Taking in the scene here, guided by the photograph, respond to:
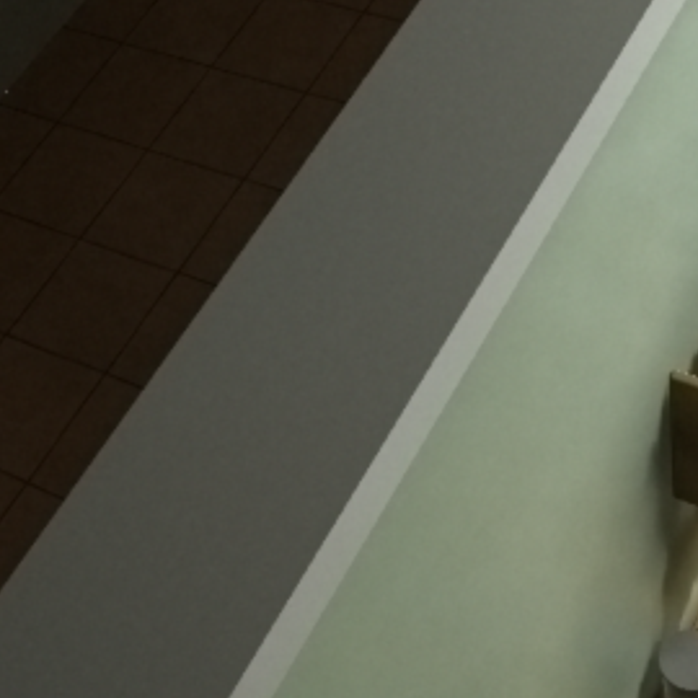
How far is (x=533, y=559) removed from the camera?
3.652ft

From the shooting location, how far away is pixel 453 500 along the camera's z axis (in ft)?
2.957

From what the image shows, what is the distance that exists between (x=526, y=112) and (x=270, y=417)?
259mm

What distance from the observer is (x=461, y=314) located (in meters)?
0.764

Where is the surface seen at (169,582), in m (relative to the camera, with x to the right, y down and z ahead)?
(-0.095, 0.124, 0.707)

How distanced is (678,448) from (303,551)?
0.815 m

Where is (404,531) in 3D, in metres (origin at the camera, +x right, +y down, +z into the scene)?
(0.036, 0.116, 0.842)

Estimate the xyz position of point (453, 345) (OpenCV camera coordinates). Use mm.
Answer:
(61, -2, 768)

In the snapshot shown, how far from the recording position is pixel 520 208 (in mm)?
799

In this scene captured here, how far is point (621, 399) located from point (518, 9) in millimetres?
423

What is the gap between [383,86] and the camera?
2.893 ft

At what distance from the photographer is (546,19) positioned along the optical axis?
88.5cm

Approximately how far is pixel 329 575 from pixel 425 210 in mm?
234

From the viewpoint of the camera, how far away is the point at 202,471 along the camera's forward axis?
2.434 feet

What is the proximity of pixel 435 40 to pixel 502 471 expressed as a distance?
0.309 meters

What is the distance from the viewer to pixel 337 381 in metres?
0.757

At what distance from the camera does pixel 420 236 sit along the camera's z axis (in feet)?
2.636
